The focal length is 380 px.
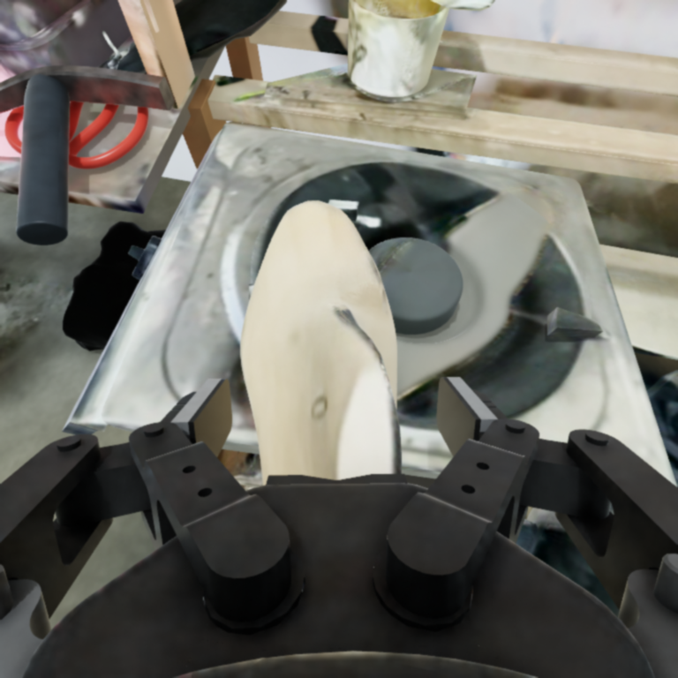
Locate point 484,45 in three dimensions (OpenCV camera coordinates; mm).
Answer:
(158, -319, 408)

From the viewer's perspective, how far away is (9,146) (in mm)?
317

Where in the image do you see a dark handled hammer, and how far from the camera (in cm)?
(50, 126), 28.1 cm

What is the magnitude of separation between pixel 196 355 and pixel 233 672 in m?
0.208

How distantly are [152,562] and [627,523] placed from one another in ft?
0.294

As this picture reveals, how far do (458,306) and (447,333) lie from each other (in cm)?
2.7

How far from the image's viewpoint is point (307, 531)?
6.8cm

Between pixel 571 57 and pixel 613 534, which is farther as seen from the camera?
pixel 571 57

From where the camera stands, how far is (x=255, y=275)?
0.827 feet

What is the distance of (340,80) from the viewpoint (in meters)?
0.366

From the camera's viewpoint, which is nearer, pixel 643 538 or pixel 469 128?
pixel 643 538

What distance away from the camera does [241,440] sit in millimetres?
195

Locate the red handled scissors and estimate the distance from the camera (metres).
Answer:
[79,140], 0.313 metres

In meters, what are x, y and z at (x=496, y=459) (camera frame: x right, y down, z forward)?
(0.033, 0.025, 0.079)

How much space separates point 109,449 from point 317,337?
3.11 inches

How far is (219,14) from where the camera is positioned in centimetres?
36.9

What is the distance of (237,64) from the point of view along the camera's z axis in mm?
527

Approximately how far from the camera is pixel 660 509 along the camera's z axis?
7.2 centimetres

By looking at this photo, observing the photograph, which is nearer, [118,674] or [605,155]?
[118,674]
